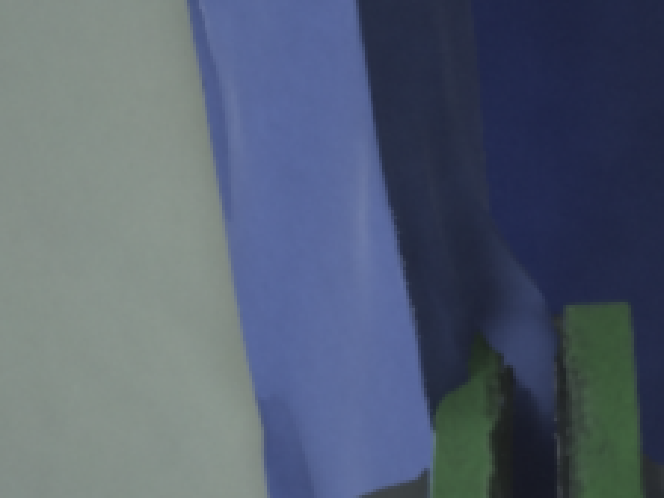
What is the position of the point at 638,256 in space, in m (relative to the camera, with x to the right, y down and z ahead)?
(0.076, 0.002, 0.337)

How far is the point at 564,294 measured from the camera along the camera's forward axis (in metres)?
0.351

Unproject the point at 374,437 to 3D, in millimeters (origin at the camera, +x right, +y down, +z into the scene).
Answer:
(11, 47, 352)

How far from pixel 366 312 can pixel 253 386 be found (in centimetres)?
10.0

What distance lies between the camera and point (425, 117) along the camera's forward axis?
0.483 ft

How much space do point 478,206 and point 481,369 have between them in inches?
0.77

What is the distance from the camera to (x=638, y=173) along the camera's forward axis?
328 millimetres

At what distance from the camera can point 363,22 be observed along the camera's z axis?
0.450 feet

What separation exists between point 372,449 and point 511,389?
21.6 cm

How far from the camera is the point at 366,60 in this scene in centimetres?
13.7

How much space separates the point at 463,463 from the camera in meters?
0.134

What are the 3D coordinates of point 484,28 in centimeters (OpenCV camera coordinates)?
(3.7, -5.4, 33.4)

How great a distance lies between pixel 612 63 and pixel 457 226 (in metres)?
0.179

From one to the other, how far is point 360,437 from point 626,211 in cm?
9.3

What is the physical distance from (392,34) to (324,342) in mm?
238

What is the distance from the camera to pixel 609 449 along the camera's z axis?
133 millimetres

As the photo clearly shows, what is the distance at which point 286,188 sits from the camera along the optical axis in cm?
35.3

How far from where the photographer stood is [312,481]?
428 millimetres
